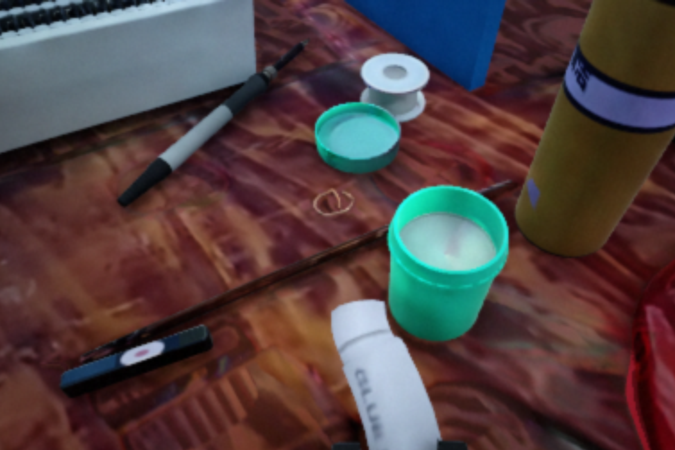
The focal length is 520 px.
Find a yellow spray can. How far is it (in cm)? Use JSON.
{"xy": [620, 65], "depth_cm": 24.3}
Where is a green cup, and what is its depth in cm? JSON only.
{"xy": [471, 239], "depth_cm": 29.3}
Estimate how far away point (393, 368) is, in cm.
17.8
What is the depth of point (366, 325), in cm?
18.8
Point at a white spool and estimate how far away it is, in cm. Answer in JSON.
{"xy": [393, 90], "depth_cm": 41.0}
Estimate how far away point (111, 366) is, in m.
0.282
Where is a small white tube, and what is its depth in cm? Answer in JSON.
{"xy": [400, 429], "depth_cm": 16.6}
